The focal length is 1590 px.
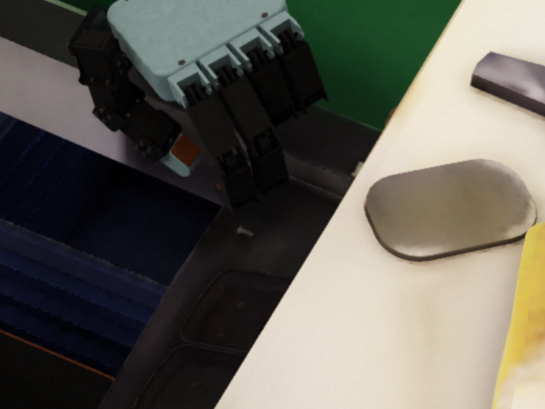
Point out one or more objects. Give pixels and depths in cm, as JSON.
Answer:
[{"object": "oval grey plate", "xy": [481, 204], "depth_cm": 50.0}]

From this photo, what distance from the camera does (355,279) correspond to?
0.481 m

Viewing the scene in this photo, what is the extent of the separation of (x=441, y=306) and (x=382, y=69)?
851mm

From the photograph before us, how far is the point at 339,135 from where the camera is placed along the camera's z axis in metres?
1.213

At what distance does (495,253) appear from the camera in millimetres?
490

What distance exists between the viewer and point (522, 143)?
20.57 inches

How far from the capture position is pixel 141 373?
3.563 feet

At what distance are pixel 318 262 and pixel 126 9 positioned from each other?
0.669 m

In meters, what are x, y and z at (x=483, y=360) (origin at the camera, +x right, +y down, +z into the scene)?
(0.062, 0.045, 0.463)

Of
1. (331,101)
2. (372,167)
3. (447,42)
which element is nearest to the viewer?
(372,167)

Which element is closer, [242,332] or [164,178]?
[242,332]

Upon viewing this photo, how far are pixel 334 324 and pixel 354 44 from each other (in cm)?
88.1

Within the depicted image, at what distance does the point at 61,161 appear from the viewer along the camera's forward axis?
6.718 feet

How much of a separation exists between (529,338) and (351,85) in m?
0.860

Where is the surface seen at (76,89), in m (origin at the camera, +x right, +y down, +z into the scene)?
(-0.157, -0.092, 1.277)

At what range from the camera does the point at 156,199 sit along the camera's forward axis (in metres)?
2.211

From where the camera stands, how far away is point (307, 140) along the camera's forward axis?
1.207 metres

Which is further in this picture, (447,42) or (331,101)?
(331,101)
